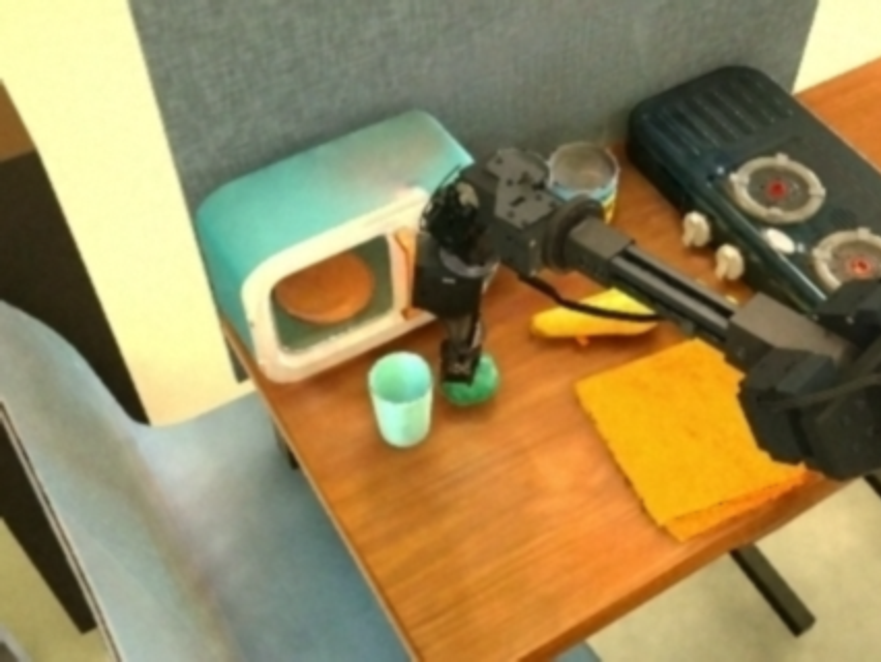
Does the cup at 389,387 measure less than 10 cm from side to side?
Yes
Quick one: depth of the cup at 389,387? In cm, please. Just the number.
89.4
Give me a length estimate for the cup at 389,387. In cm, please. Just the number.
7.8
